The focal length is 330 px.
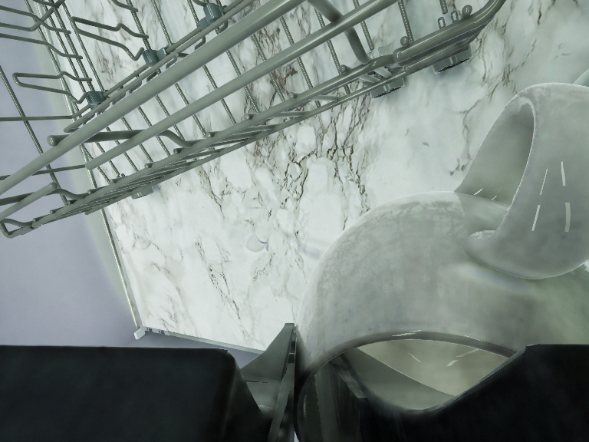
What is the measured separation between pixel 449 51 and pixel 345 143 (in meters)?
0.146

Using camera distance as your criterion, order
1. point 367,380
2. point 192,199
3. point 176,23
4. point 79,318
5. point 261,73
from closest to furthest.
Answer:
point 367,380
point 261,73
point 176,23
point 192,199
point 79,318

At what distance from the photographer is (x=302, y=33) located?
31.3 cm

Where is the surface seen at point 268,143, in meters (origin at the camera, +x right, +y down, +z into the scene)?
(-0.030, -0.086, 0.364)

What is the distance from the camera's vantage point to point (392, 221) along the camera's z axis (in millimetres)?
99

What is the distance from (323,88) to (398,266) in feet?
0.375

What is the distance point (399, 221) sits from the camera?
98mm

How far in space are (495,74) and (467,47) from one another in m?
0.083

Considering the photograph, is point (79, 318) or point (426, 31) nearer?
point (426, 31)

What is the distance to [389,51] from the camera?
28.9 cm

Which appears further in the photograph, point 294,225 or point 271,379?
point 294,225

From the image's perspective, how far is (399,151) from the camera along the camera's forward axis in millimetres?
312

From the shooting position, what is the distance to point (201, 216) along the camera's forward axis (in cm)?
43.7

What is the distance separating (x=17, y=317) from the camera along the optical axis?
0.443m

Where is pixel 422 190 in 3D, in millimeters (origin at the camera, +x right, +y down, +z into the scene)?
(124, -29, 315)

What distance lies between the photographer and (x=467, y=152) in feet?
0.949

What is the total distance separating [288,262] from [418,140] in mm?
203
